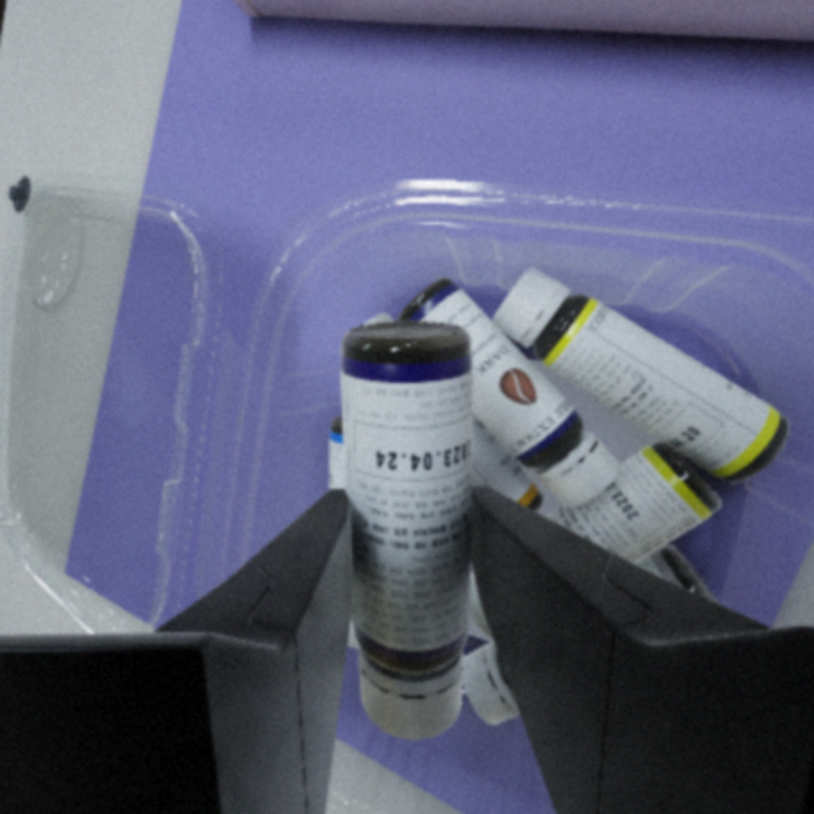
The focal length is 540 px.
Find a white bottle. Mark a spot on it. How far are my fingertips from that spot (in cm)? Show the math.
Where the fingertips would meet: pixel (403, 515), depth ≈ 10.6 cm
White bottle: pixel (389, 501), depth ≈ 9.1 cm
Ahead = object depth - fingertip depth = 9.1 - 10.6 = -1.5 cm
Right of the fingertips ≈ -0.4 cm
Down from the fingertips ≈ -0.7 cm
Straight-line distance = sqrt(ahead^2 + right^2 + down^2) = sqrt((-1.5)^2 + (-0.4)^2 + (-0.7)^2) = 1.7 cm
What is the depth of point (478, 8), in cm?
16.4
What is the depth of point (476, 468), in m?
0.162
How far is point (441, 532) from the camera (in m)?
0.092
